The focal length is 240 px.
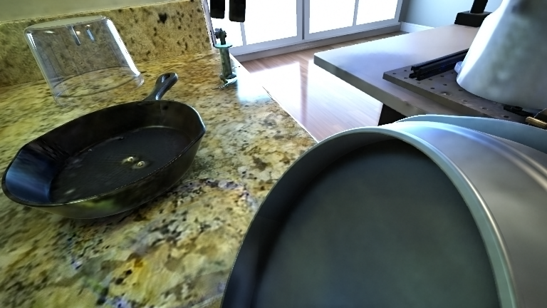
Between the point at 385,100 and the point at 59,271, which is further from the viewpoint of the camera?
the point at 385,100

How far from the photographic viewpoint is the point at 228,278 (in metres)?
0.109

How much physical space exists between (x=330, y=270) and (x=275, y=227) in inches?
1.96

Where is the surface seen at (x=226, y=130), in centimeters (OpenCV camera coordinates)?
(-5.5, -2.8, 28.3)

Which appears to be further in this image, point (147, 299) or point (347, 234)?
point (147, 299)

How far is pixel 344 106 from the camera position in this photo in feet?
7.218

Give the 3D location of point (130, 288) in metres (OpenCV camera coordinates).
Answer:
(-0.086, 0.081, 0.147)

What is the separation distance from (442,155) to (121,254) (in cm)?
19.3

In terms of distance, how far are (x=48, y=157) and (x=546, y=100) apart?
21.74 inches

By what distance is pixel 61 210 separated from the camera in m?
0.168

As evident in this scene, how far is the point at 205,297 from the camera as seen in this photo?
0.458 feet

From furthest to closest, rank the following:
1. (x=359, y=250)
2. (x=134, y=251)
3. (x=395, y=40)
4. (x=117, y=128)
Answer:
(x=395, y=40)
(x=117, y=128)
(x=134, y=251)
(x=359, y=250)

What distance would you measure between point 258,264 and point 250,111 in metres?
0.222

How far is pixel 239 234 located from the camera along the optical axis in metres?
0.171

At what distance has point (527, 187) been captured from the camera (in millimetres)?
41

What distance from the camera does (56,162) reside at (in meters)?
0.236

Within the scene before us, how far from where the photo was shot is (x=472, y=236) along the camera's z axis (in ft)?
0.171
